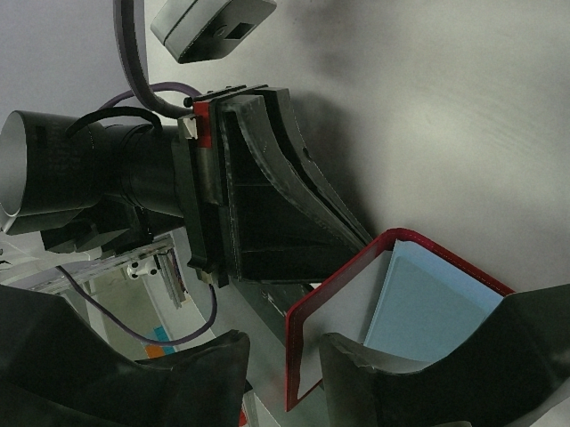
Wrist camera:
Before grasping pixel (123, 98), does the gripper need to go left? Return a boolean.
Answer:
True
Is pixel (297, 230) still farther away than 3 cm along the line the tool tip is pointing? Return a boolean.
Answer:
True
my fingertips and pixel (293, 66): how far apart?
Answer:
Approx. 15.2 cm
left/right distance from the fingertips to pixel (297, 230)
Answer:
Right by 0.7 cm
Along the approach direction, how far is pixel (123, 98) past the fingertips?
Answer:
Approx. 13.1 cm
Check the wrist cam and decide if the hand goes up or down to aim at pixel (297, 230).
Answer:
Up
